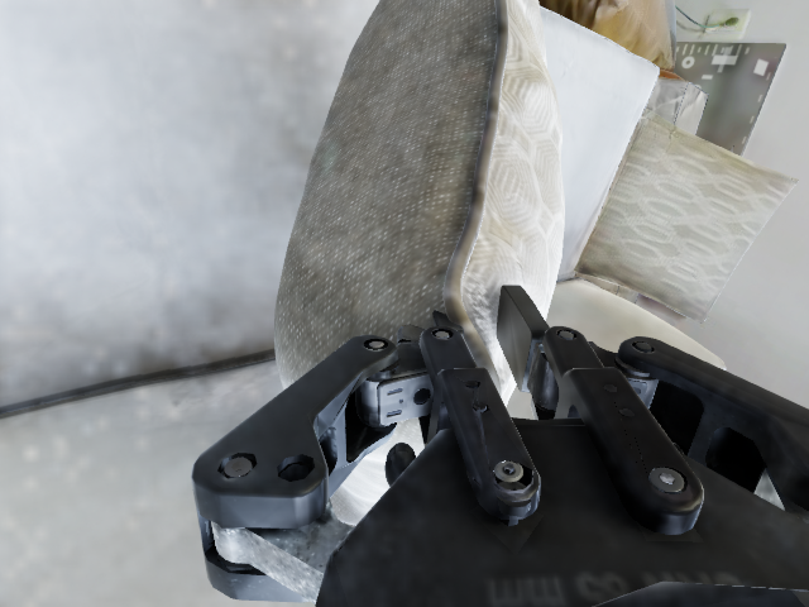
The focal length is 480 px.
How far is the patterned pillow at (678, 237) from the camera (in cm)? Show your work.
True size ≈ 43.2 cm
Opposite edges: (650, 298), (721, 146)
Apparent size = √((721 − 650)² + (298 − 146)²) = 168 px
Depth = focal length × true size / apparent size = 480 × 43.2 / 168 = 123.4 cm
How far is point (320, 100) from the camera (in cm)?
62.7
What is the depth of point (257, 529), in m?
0.081
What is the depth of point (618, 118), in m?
1.252
